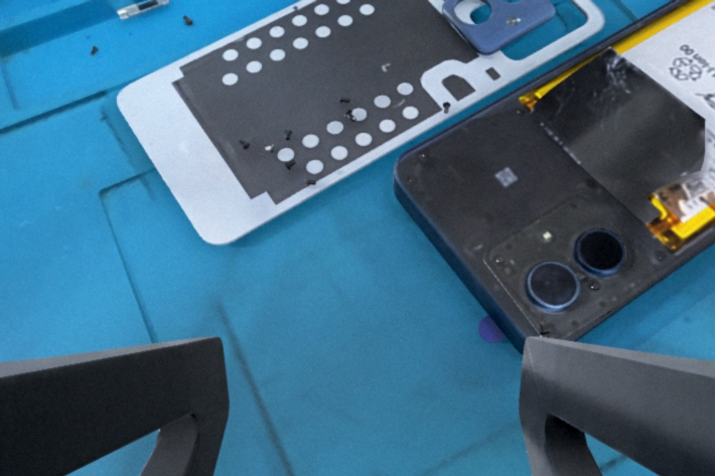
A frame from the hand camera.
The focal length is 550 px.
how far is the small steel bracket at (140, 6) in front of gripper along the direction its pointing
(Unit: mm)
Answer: About 145 millimeters along the axis.
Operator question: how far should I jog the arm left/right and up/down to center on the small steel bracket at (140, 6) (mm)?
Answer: 88 millimeters to the left and 73 millimeters up to line up with the small steel bracket at (140, 6).
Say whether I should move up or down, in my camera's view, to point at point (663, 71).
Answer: Camera frame says up.
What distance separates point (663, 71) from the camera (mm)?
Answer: Estimated at 178 millimeters.
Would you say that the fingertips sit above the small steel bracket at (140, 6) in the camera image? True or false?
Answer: False.
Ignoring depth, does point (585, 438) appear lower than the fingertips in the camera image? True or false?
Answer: True.
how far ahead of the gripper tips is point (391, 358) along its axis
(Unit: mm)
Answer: Around 55 millimeters to go.
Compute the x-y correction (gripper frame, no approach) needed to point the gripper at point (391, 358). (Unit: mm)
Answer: The alignment correction needed for point (391, 358) in the end effector's frame is 3 millimeters to the right and 25 millimeters down.
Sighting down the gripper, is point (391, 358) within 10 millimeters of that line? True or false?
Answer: False
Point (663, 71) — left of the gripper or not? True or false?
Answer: False
